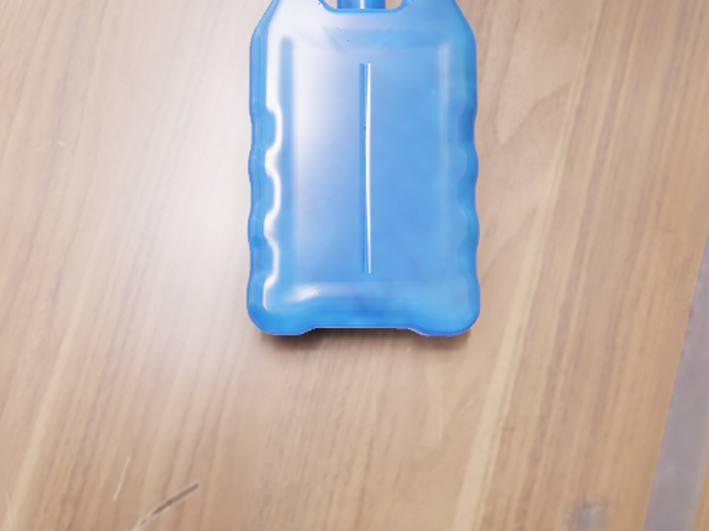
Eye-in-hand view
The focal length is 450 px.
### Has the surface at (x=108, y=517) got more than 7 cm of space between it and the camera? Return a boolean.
true

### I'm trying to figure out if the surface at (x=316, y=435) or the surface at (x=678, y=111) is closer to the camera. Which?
The nearer one is the surface at (x=316, y=435).

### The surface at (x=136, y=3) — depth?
Maybe 19.3 cm.

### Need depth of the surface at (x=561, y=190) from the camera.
I'd say 20.3 cm.

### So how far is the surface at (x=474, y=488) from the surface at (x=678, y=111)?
Somewhere around 18.1 cm.

